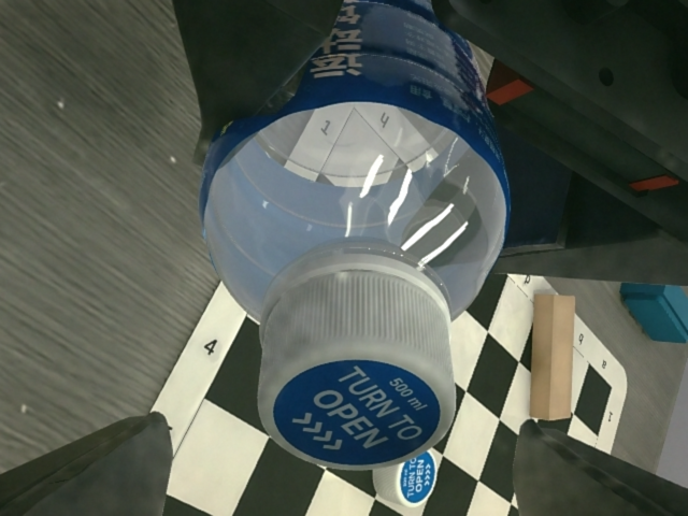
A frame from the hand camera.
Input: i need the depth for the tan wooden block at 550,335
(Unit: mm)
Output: around 422 mm
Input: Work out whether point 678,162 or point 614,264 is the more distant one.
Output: point 614,264
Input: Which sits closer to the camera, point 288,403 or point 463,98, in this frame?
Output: point 288,403
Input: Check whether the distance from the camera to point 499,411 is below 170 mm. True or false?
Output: false
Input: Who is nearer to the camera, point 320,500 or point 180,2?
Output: point 180,2
